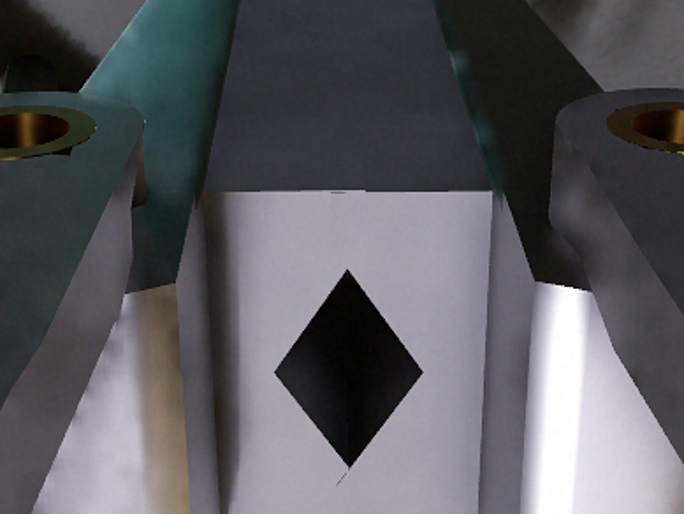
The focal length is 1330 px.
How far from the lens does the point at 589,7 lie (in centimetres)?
15.0

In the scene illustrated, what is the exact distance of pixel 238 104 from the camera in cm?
7.3

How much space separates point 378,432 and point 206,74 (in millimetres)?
23

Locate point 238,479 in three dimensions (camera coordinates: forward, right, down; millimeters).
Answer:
(68, -5, 11)

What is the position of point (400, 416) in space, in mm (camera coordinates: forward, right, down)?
(67, 3, 8)

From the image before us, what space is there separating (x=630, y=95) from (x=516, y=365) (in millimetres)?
12

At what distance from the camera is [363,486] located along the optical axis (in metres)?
0.07

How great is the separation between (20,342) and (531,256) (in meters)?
0.02

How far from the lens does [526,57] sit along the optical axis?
7.8cm

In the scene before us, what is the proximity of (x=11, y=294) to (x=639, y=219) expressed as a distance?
0.02 meters

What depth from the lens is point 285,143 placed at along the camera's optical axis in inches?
2.66

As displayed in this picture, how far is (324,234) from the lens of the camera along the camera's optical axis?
6.3 cm

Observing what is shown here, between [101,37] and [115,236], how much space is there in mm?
112

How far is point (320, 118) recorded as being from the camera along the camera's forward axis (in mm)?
71

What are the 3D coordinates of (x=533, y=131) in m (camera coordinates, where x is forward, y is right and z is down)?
(0.067, 0.010, -0.006)

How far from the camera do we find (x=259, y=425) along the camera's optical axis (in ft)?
0.22

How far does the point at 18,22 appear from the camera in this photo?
15.1 cm

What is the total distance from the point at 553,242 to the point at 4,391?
26 mm
